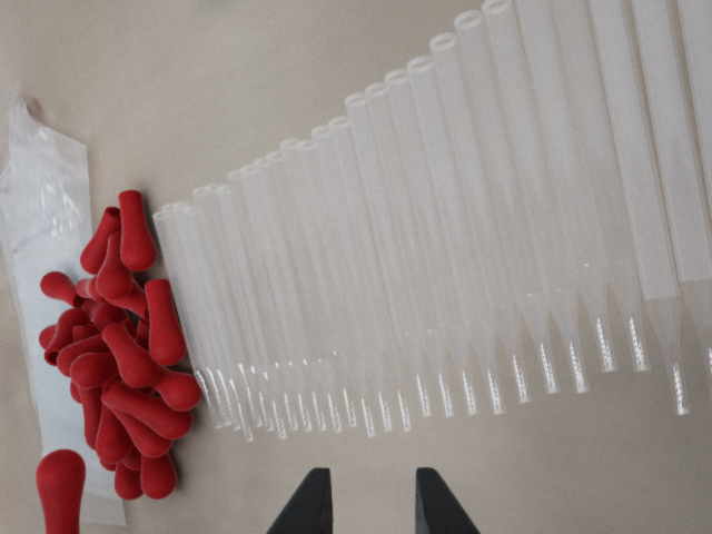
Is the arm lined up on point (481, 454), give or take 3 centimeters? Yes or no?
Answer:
No.
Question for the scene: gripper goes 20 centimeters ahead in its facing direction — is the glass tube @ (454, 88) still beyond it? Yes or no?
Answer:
No.
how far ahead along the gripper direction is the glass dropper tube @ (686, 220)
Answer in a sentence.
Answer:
Measured along the approach axis, the fingertips are short of the glass dropper tube @ (686, 220) by 3.8 centimeters.
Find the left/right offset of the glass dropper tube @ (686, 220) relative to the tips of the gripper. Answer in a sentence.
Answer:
In the left-right direction, the glass dropper tube @ (686, 220) is displaced from the claw by 6.1 centimeters right.
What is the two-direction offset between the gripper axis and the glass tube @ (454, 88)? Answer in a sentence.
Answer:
The in-plane displacement from the gripper axis to the glass tube @ (454, 88) amounts to 2.0 centimeters right and 5.3 centimeters up.
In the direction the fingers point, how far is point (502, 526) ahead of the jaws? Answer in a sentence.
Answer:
The remaining forward travel before the fingers are even with point (502, 526) is 4.4 centimeters.
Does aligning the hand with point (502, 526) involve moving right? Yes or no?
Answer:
Yes.
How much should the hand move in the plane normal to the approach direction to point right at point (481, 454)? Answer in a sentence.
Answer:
The alignment correction needed for point (481, 454) in the gripper's frame is 3.0 centimeters right and 3.8 centimeters down.
